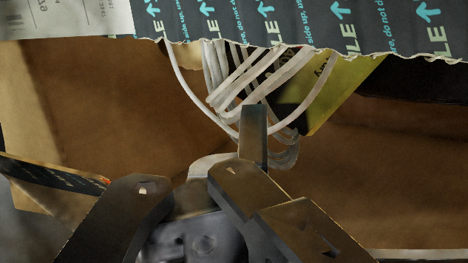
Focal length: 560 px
<question>How far ahead of the fingertips, in the direction they point, is the white coil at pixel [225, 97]? In mm, please.</question>
<answer>121 mm</answer>
<question>Would a 130 mm advance of the TCP along its approach vector fall short of the spot at pixel [454, 154]? Yes or no?</question>
<answer>yes</answer>
<question>need to line the fingers up with the white coil, which way, left or right?</question>
<answer>left</answer>
<question>Is the spot at pixel [87, 182] further left than the gripper is? Yes or no?</question>
<answer>yes</answer>
<question>In the picture from the camera on the wrist, what's the up/down difference between the spot at pixel [454, 154] and the gripper's direction line? In mm, please.</question>
<answer>120 mm down</answer>
<question>fingertips to the spot at pixel [87, 182], forward component along the approach axis only? In mm, please.</question>
<answer>76 mm</answer>
